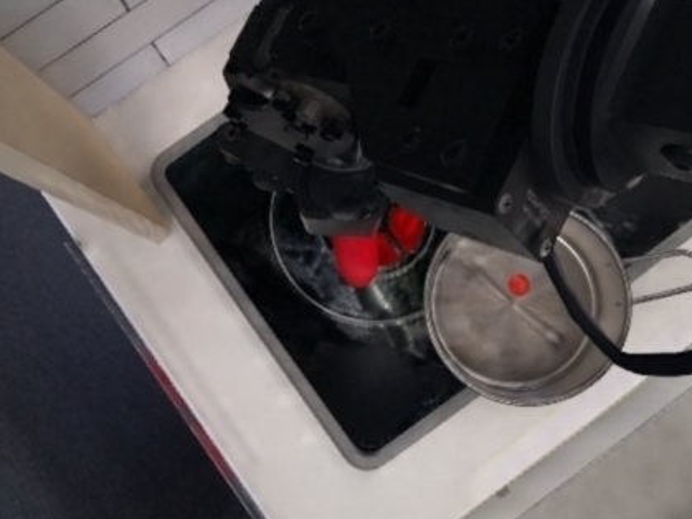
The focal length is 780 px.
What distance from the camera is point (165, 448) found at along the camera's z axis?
29.60 inches

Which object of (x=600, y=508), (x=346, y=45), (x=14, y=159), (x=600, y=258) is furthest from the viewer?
(x=600, y=508)

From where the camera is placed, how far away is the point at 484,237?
0.165m

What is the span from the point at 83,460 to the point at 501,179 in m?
0.527

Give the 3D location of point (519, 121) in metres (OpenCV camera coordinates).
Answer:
(0.033, -0.026, 0.146)

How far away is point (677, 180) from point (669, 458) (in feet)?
2.554

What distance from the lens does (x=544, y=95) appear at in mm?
139

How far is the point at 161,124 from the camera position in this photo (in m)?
0.411

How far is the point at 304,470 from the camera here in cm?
39.5

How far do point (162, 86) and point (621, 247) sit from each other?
0.253 metres

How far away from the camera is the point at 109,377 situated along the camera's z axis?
0.742 meters

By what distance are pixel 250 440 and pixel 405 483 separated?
81 mm

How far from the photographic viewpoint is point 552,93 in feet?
0.451

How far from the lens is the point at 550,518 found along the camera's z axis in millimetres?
1057

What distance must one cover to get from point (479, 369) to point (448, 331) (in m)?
0.025

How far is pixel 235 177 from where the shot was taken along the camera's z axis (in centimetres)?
40.5

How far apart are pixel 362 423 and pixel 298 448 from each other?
0.035 metres

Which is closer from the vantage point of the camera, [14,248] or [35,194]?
[14,248]

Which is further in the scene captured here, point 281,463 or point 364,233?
point 281,463

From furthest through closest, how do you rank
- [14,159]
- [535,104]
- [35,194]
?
[35,194] → [14,159] → [535,104]

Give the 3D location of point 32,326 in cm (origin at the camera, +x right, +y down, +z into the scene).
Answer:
(-26.4, 5.6, 66.2)

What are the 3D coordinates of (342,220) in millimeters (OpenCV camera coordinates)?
(-1, -13, 262)
